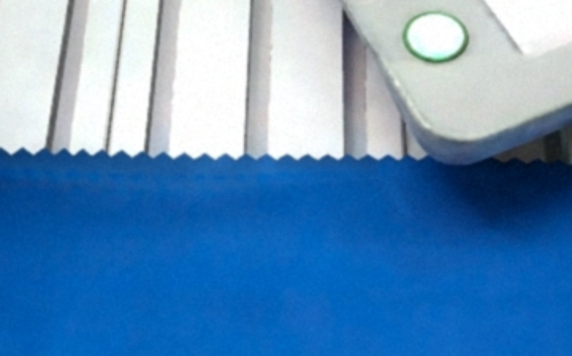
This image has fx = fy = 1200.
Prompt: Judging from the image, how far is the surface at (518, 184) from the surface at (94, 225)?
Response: around 165 millimeters

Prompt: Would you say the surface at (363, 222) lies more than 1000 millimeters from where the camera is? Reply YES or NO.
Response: NO

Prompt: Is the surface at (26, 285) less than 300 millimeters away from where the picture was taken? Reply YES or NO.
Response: NO

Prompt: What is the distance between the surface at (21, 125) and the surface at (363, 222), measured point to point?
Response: around 146 millimeters

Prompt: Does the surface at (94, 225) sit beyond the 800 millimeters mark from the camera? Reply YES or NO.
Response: NO

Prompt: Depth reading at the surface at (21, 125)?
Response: around 491 millimeters

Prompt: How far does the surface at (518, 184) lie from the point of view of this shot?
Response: around 467 millimeters

